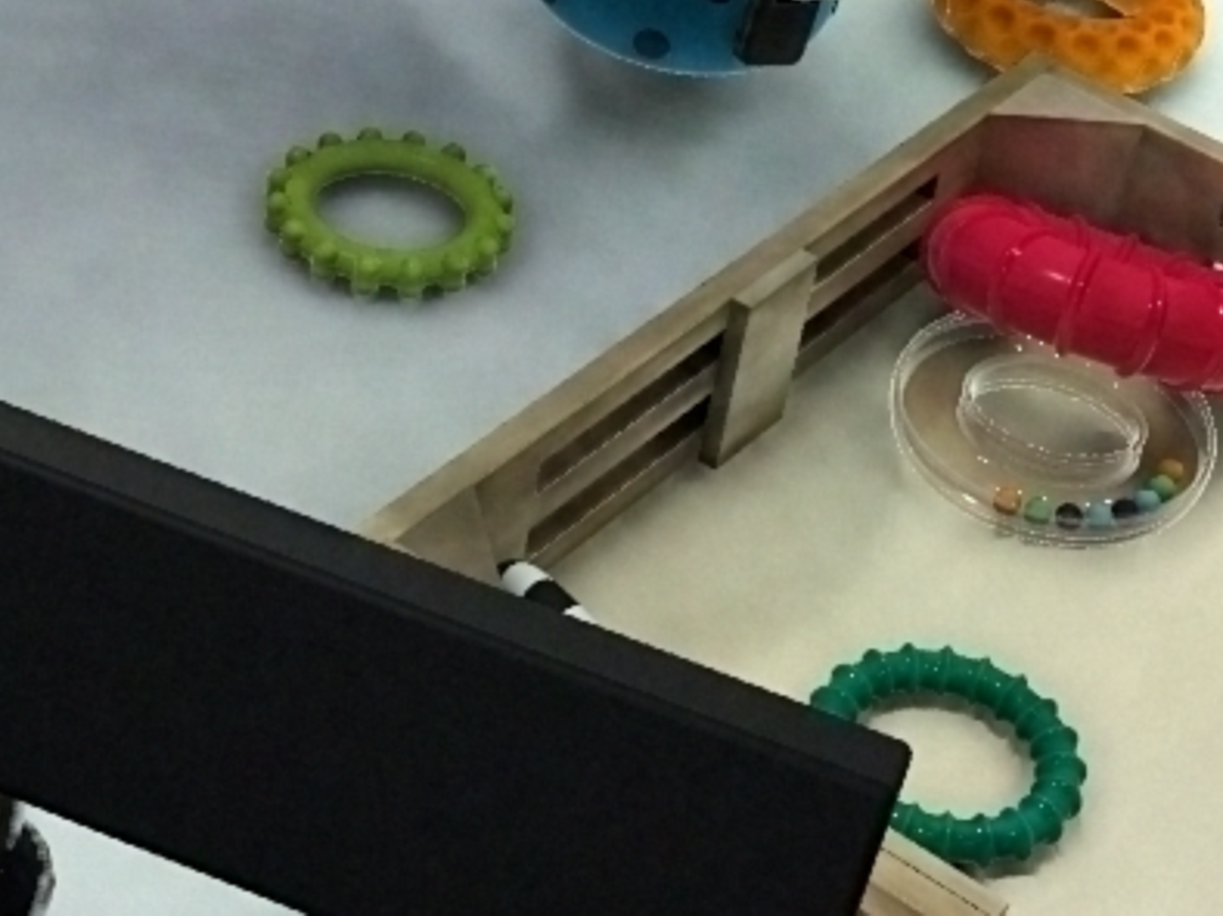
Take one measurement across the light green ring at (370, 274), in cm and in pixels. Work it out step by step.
Actual span ≈ 6.6 cm
Edges: (267, 204), (514, 223)
Span in the image = √((514 − 267)² + (223 − 204)²) = 248 px
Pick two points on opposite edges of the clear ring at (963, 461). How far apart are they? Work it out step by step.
Actual span ≈ 8.1 cm
Edges: (891, 390), (1200, 495)
Span in the image = √((1200 − 891)² + (495 − 390)²) = 326 px
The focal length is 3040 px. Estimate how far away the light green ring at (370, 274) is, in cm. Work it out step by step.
Depth = focal length × actual span / span in the image = 3040 × 6.6 / 248 = 80.9 cm
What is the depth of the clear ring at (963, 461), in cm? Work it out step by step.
Depth = focal length × actual span / span in the image = 3040 × 8.1 / 326 = 75.5 cm
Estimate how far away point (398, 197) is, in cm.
83.9
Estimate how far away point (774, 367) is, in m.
0.761
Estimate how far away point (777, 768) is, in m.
0.271
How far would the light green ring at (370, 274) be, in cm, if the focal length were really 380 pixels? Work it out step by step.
Depth = focal length × actual span / span in the image = 380 × 6.6 / 248 = 10.1 cm
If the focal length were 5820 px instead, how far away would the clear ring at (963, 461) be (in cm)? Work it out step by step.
Depth = focal length × actual span / span in the image = 5820 × 8.1 / 326 = 144.6 cm
